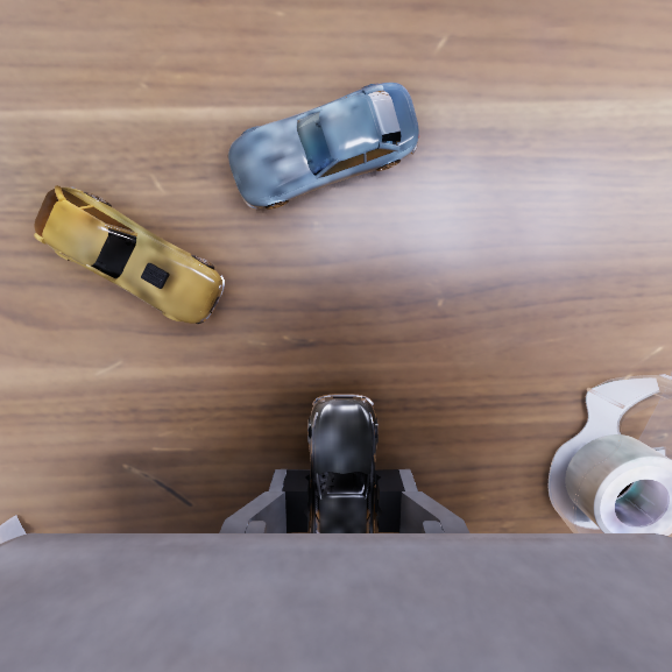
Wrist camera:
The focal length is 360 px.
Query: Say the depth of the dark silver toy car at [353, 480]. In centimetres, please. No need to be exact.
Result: 14 cm
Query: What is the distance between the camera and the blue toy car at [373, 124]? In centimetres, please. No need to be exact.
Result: 13 cm
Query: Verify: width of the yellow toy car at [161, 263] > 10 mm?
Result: yes
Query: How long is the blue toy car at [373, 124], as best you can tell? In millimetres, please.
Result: 72 mm
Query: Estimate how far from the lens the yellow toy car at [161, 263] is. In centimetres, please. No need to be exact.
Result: 14 cm
